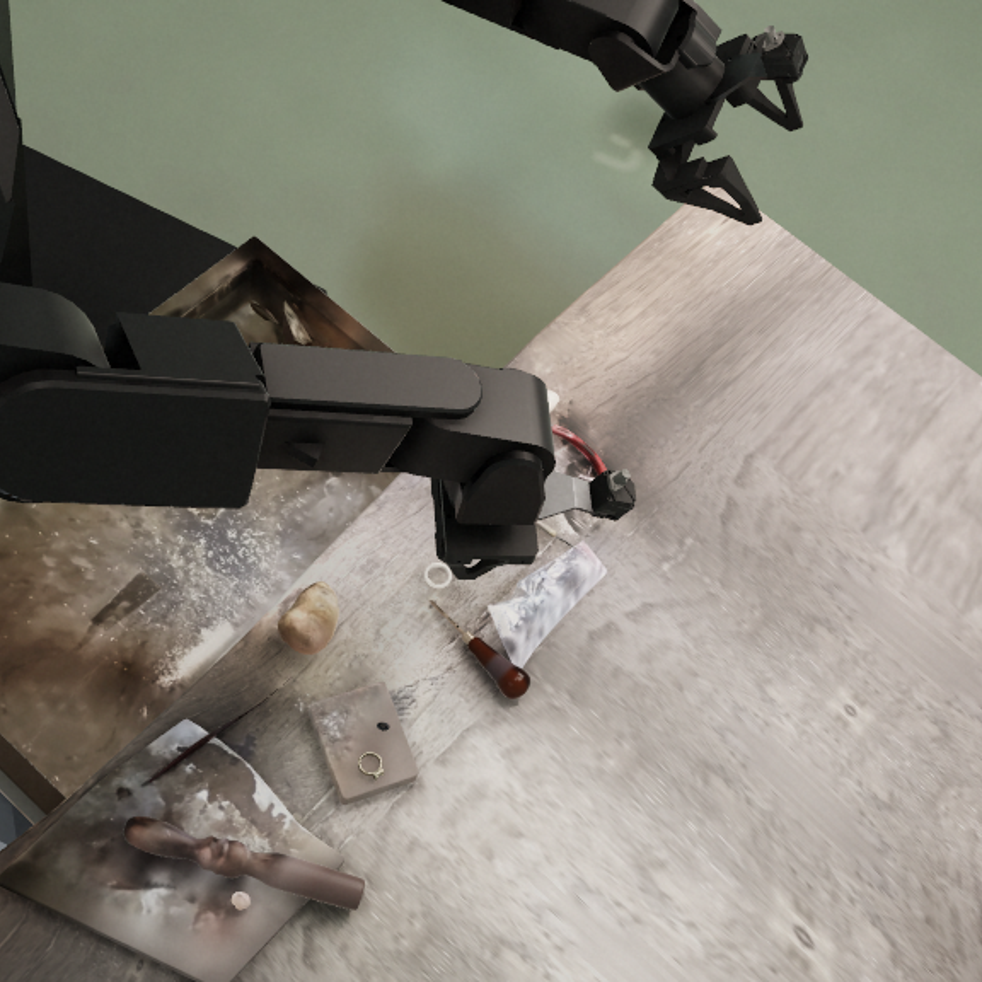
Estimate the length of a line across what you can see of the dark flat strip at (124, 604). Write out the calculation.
True size ≈ 5.7 cm
Edge pixels: (101, 627), (152, 579)
Size in pixels = √((152 - 101)² + (627 - 579)²) = 70 px
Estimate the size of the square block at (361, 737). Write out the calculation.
True size ≈ 8.0 cm
Edge pixels: (345, 692), (381, 792)
Size in pixels = √((381 - 345)² + (792 - 692)²) = 106 px
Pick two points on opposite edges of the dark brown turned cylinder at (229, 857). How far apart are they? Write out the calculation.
True size ≈ 17.2 cm
Edge pixels: (123, 828), (364, 896)
Size in pixels = √((364 - 123)² + (896 - 828)²) = 250 px
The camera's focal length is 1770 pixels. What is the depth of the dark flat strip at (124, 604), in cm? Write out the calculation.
Distance = focal length · true size / size in pixels = 1770 · 5.7 / 70 = 144.1 cm
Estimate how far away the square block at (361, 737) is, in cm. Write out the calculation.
Distance = focal length · true size / size in pixels = 1770 · 8.0 / 106 = 133.6 cm
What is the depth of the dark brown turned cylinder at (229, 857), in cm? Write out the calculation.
Distance = focal length · true size / size in pixels = 1770 · 17.2 / 250 = 121.8 cm
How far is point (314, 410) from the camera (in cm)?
108.2
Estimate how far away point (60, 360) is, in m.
0.995
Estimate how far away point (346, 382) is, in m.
1.092
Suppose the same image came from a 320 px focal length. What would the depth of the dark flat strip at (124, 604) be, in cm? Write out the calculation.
Distance = focal length · true size / size in pixels = 320 · 5.7 / 70 = 26.1 cm
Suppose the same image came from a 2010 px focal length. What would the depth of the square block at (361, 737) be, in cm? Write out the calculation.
Distance = focal length · true size / size in pixels = 2010 · 8.0 / 106 = 151.7 cm
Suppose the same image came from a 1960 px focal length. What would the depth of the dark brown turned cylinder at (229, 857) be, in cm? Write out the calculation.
Distance = focal length · true size / size in pixels = 1960 · 17.2 / 250 = 134.8 cm
